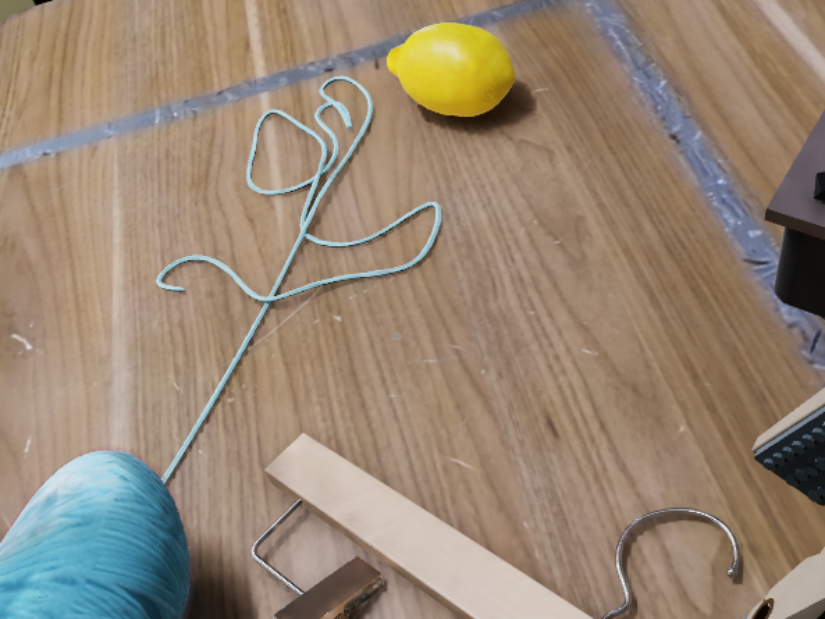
<question>Can you measure the yellow lemon at (x=459, y=75) to the loose yarn at (x=338, y=105) in cm?</question>
<answer>11.1 cm</answer>
<question>what is distance of the loose yarn at (x=338, y=105) to the camera
Give it in cm.</question>
<answer>72.3 cm</answer>
<question>Let's figure out how wide the yellow lemon is. Give it in cm.</question>
<answer>6.4 cm</answer>
